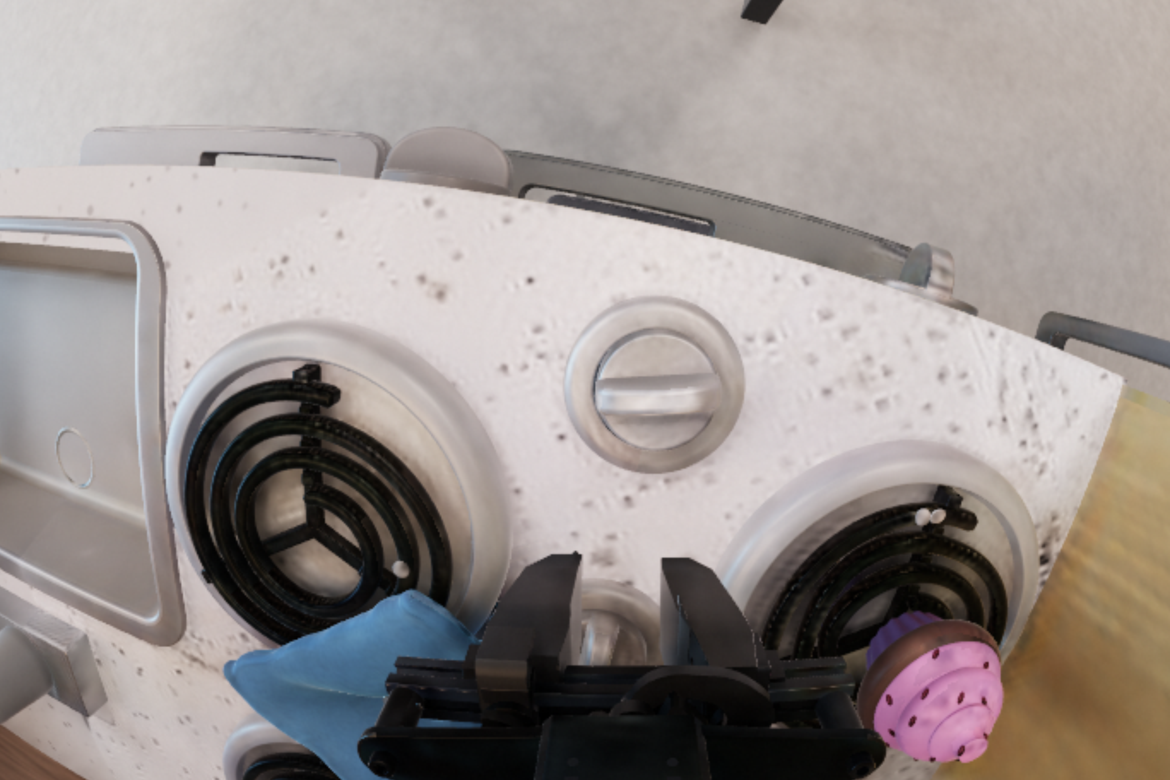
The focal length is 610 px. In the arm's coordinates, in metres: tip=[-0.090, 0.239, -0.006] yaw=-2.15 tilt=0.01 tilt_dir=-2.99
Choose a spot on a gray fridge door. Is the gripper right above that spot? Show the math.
Gray fridge door: pixel (1152, 349)
Spot straight below the gripper: (620, 529)
Offset right in the image ≈ 0.253 m
Offset up in the image ≈ 0.064 m
Image right, in the arm's axes = (cos(yaw), sin(yaw)) = (cos(-2.15), sin(-2.15)) = (-0.547, -0.837)
Image up, in the arm's axes = (-sin(yaw), cos(yaw)) = (0.837, -0.547)
Move = offset right · image right + offset up · image up = 0.253 · (-0.547, -0.837) + 0.064 · (0.837, -0.547) = (-0.085, -0.247) m
New position = tip + move = (-0.090, 0.239) + (-0.085, -0.247) = (-0.175, -0.008) m
Distance to move = √((-0.085)² + (-0.247)²) = 0.261 m
Lined up (within 0.02 m)? 0.261 ≥ 0.02, so no
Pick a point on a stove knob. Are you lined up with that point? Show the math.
Stove knob: pixel (669, 407)
Spot straight below the gripper: (620, 529)
Offset right in the image ≈ 0.014 m
Offset up in the image ≈ 0.046 m
Image right, in the arm's axes = (cos(yaw), sin(yaw)) = (cos(-2.15), sin(-2.15)) = (-0.547, -0.837)
Image up, in the arm's axes = (-sin(yaw), cos(yaw)) = (0.837, -0.547)
Move = offset right · image right + offset up · image up = 0.014 · (-0.547, -0.837) + 0.046 · (0.837, -0.547) = (0.031, -0.037) m
New position = tip + move = (-0.090, 0.239) + (0.031, -0.037) = (-0.059, 0.202) m
Distance to move = √(0.031² + (-0.037)²) = 0.048 m
Lined up (within 0.02 m)? 0.048 ≥ 0.02, so no
